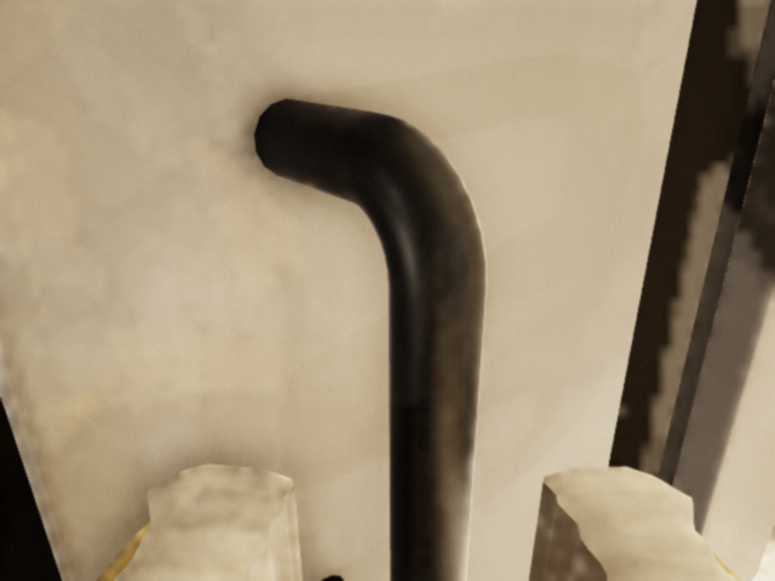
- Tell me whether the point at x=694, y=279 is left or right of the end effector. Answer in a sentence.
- Aligning the TCP with the point at x=694, y=279 requires a shift to the right.
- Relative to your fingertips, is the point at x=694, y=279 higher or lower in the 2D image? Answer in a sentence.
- In the 2D image, the point at x=694, y=279 appears higher than the fingertips.
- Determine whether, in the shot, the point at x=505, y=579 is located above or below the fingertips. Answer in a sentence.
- In the shot, the point at x=505, y=579 is below the fingertips.
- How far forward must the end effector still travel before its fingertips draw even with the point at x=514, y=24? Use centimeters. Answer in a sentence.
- Along the gripper's pointing direction, the point at x=514, y=24 lies ahead of the fingertips by 4.2 cm.
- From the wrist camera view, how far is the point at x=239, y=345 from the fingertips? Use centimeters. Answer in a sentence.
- From the fingertips, the distance to the point at x=239, y=345 comes to 3.1 cm.
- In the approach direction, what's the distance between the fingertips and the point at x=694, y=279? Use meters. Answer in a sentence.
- For the fingertips to be even with the point at x=694, y=279, the arm must advance 0.261 m.
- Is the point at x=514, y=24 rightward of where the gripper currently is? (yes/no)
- Yes
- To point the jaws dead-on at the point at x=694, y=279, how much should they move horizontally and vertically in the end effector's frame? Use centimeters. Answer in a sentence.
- The alignment correction needed for the point at x=694, y=279 in gripper coordinates is 18.3 cm right and 8.1 cm down.
